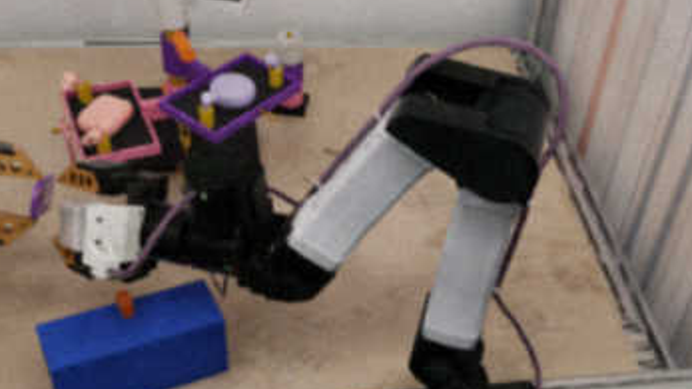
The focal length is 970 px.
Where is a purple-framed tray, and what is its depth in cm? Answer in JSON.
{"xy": [268, 88], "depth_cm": 109.5}
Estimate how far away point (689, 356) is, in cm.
119.1
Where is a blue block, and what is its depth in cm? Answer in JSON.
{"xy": [90, 352], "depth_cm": 96.7}
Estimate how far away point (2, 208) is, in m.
1.22
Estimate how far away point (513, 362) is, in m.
1.13
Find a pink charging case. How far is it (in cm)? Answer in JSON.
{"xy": [112, 114], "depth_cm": 109.3}
